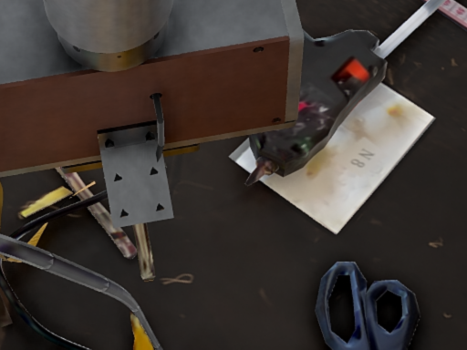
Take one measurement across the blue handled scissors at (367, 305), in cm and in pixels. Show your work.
Actual size ≈ 5.4 cm
Endpoints: (315, 305), (418, 305)
Apparent size = 418 − 315 = 103 px
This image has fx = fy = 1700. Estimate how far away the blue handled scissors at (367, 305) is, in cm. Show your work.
Distance from the camera = focal length × actual size / apparent size = 1700 × 5.4 / 103 = 89.1 cm
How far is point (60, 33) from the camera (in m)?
0.67
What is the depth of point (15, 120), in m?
0.71
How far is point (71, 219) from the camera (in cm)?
93.4
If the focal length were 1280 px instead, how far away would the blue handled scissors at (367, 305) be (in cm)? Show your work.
Distance from the camera = focal length × actual size / apparent size = 1280 × 5.4 / 103 = 67.1 cm
